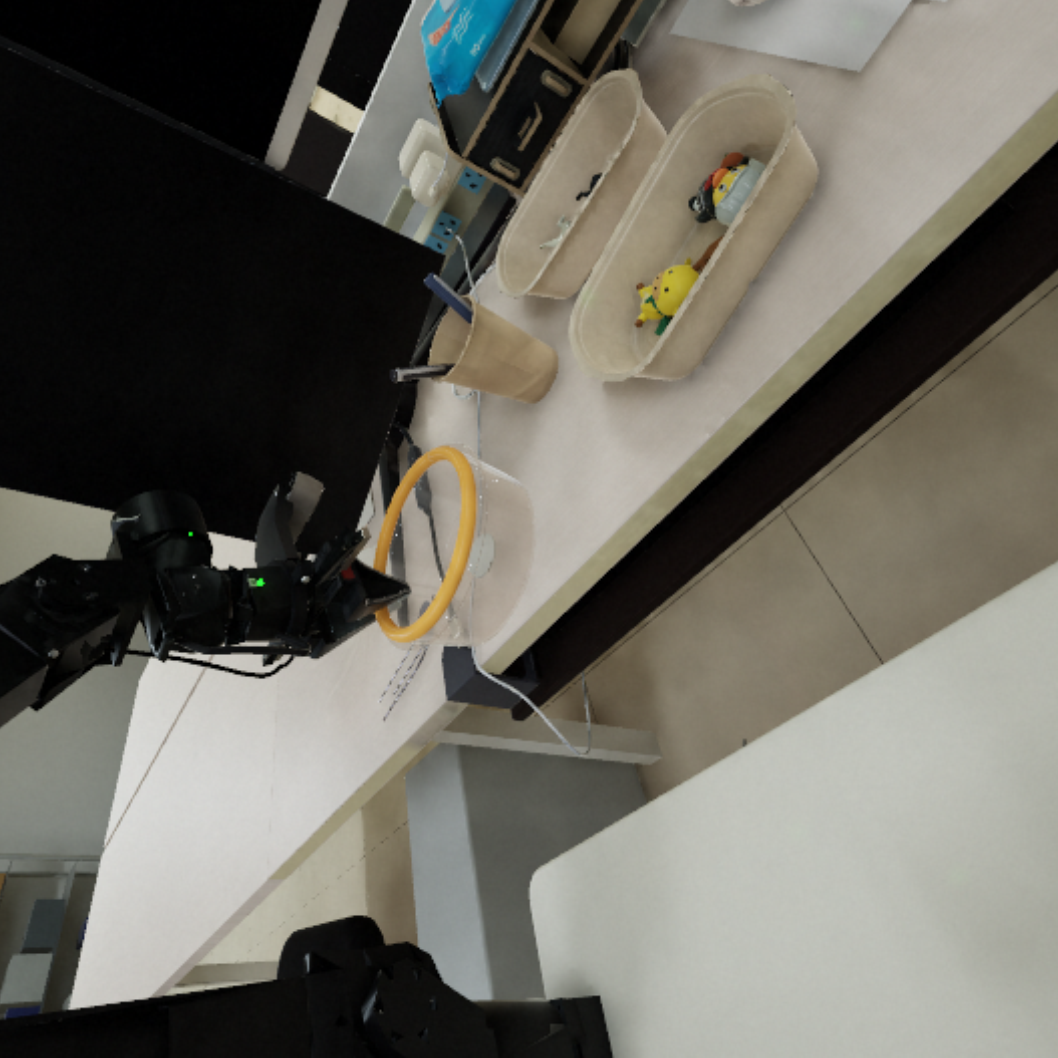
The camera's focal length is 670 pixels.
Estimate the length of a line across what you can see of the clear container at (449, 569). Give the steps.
True size ≈ 13.4 cm
Endpoints: (428, 645), (481, 462)
Size in the image = √((481 - 428)² + (645 - 462)²) = 191 px
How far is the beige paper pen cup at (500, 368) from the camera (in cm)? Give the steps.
True size ≈ 11.0 cm
Endpoints: (437, 328), (543, 396)
Size in the image = √((543 - 437)² + (396 - 328)²) = 126 px
Depth = focal length · true size / size in the image = 670 · 11.0 / 126 = 58.5 cm
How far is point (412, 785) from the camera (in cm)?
125.3
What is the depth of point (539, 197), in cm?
60.7
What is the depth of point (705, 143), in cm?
43.8
